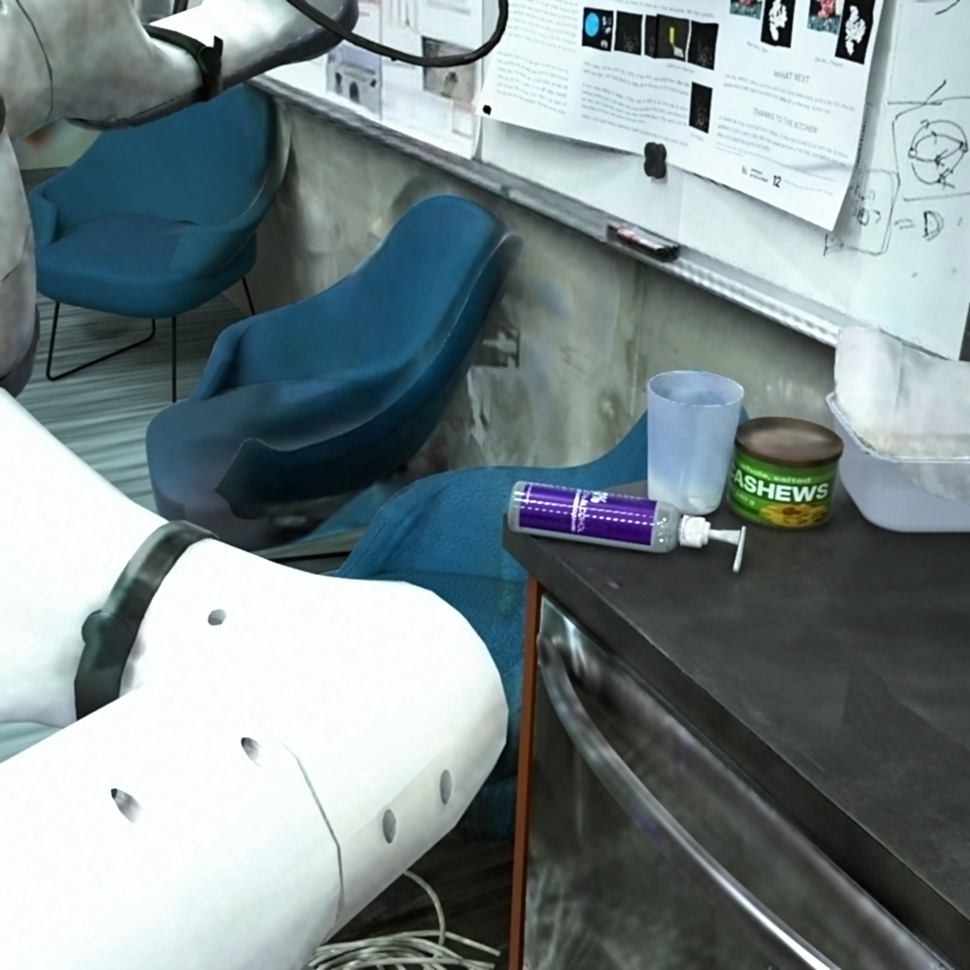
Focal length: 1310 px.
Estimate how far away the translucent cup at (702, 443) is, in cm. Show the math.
Real size ≈ 8.0 cm
Edges: (647, 443), (732, 443)
Apparent size = 732 − 647 = 85 px
Distance from the camera = focal length × real size / apparent size = 1310 × 8.0 / 85 = 123.3 cm
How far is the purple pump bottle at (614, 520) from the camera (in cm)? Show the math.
Real size ≈ 21.3 cm
Edges: (509, 501), (743, 545)
Apparent size = √((743 − 509)² + (545 − 501)²) = 238 px
Distance from the camera = focal length × real size / apparent size = 1310 × 21.3 / 238 = 117.2 cm
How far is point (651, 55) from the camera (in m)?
2.142
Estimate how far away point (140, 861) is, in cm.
37.9
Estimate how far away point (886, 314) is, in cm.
179.7
